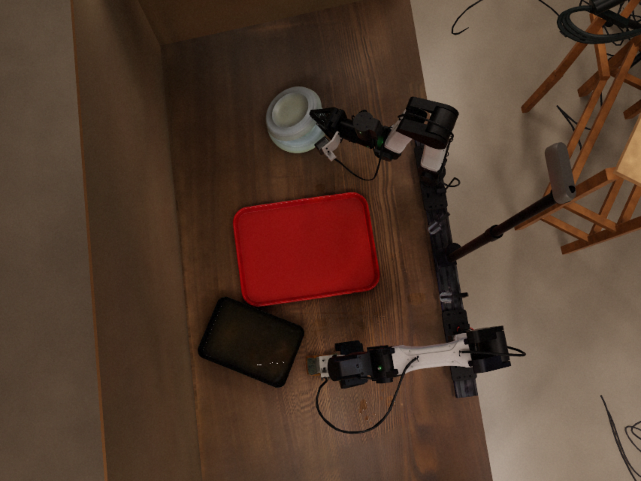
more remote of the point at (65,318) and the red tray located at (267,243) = point at (65,318)
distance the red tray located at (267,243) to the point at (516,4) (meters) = 1.78
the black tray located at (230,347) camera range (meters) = 1.75
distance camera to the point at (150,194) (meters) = 1.53
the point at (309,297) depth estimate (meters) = 1.77
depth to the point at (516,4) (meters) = 2.77
